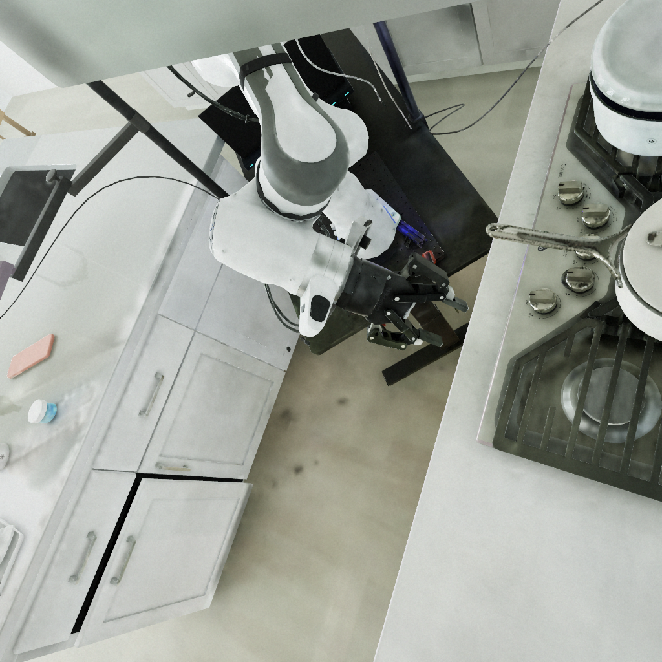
**Question:** Checking: how far is the stove grate at 598,472 from the white saucepan at 631,301?
**Answer:** Roughly 24.9 cm.

**Question:** In this picture, how far from the camera is the stove grate at 598,472?
**Answer:** It's roughly 62.8 cm from the lens.

**Question:** For the log: distance between the surface at 76,218 and the surface at 53,584?
**Answer:** They're about 126.0 cm apart.

